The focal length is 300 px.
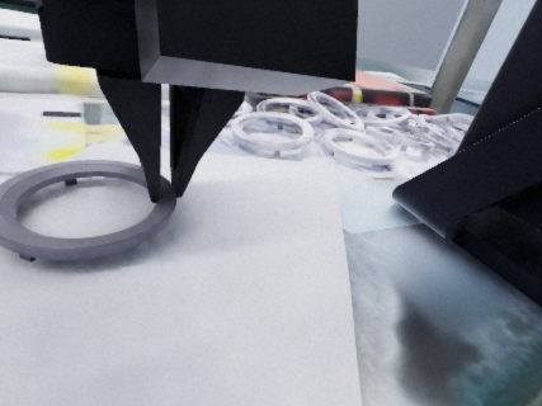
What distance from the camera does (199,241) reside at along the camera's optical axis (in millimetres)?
170

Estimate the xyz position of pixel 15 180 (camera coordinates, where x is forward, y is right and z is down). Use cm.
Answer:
(16.4, -13.2, -1.2)

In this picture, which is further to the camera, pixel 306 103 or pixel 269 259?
pixel 306 103

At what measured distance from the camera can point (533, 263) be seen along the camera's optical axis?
187mm

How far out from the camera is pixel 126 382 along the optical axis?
10.5 cm

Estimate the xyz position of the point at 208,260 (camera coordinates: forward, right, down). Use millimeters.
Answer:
(159, -32, 30)

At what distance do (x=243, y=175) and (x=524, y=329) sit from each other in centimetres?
20.3

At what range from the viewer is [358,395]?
0.373 feet

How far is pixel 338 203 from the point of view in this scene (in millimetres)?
235

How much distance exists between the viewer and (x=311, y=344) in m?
0.128

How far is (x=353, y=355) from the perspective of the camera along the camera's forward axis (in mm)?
127

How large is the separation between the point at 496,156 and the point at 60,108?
1.175 ft

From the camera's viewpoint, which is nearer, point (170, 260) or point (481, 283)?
point (170, 260)

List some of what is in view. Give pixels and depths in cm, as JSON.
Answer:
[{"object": "grey ring", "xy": [15, 235], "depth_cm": 13.3}]

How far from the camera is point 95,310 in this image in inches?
4.93

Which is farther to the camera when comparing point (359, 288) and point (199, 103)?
point (359, 288)

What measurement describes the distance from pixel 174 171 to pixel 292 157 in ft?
0.481
